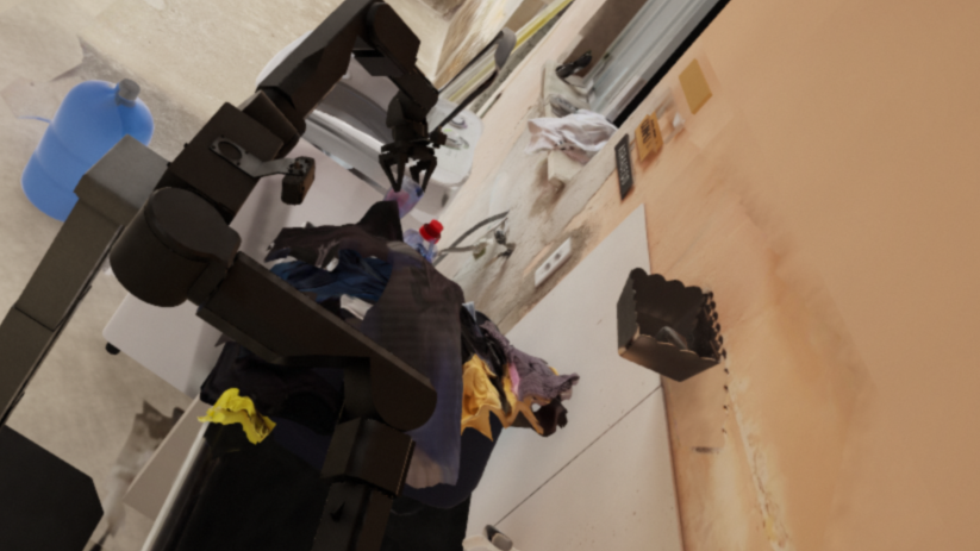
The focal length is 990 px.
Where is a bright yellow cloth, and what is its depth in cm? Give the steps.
Location: (245, 414)
Edge pixels: (216, 401), (257, 442)
Size in pixels = √((257 − 216)² + (442 − 401)²) = 58 px
Real size ≈ 9.0 cm
Depth = focal length × real size / size in pixels = 990 × 9.0 / 58 = 153.6 cm
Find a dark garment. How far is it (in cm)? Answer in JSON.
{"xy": [406, 306], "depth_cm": 169.5}
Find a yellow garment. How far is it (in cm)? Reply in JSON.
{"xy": [472, 401], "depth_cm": 164.5}
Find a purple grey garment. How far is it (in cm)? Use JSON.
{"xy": [541, 384], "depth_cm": 169.4}
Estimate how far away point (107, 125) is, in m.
2.94
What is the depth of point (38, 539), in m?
1.97
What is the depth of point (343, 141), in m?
2.38
